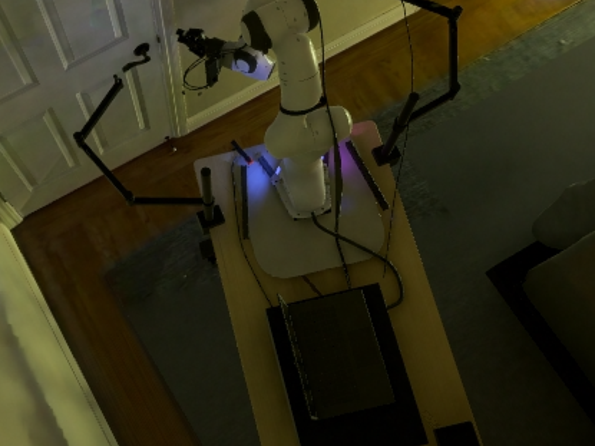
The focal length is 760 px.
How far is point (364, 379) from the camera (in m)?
2.205
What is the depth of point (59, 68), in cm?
259.8
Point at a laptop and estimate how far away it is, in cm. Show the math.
Location: (353, 366)
Endpoints: (322, 298), (352, 411)
Size in pixels = √((352 − 322)² + (411 − 298)²) = 117 px
True size ≈ 33.5 cm
Distance = focal length × true size / size in pixels = 760 × 33.5 / 117 = 217.6 cm
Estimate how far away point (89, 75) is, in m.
2.737
